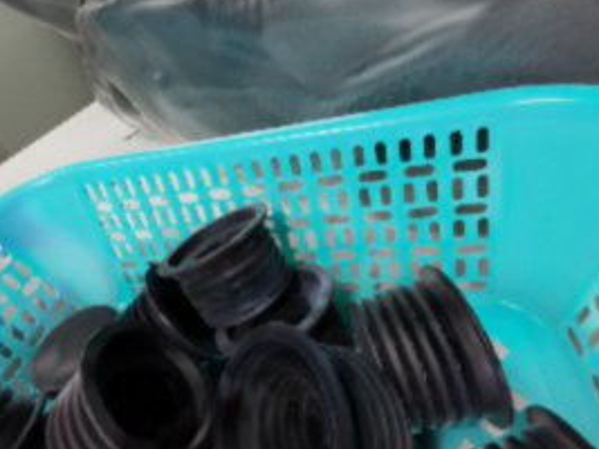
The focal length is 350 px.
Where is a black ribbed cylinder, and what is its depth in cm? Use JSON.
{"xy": [337, 441], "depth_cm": 5.4}
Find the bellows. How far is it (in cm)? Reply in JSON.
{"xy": [449, 360], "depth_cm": 7.3}
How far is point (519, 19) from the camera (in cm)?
8.9
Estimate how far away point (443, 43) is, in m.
0.097
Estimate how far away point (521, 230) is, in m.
0.100
